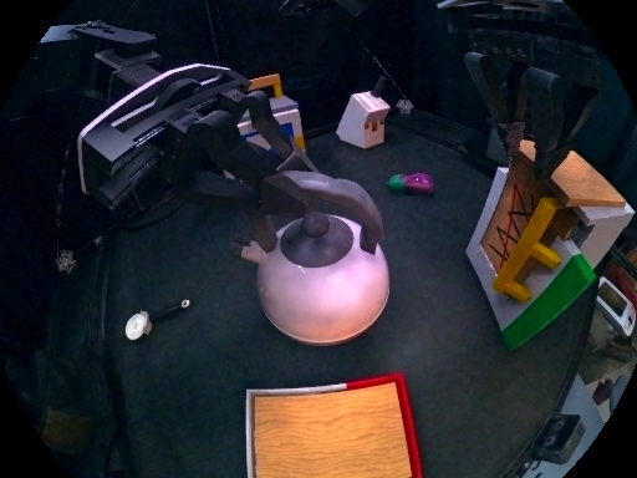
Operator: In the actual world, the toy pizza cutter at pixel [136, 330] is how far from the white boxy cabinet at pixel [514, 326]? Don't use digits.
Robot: four hundred fifty-six millimetres
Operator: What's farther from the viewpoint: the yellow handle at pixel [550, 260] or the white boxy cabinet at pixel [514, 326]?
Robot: the white boxy cabinet
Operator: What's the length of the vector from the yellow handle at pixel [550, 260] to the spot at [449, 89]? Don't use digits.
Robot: seven hundred seventeen millimetres
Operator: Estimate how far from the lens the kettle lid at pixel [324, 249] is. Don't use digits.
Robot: one hundred sixty-six millimetres
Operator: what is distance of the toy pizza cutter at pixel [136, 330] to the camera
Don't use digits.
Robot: two hundred thirty-nine millimetres
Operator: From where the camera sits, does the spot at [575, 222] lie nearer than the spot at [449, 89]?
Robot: yep
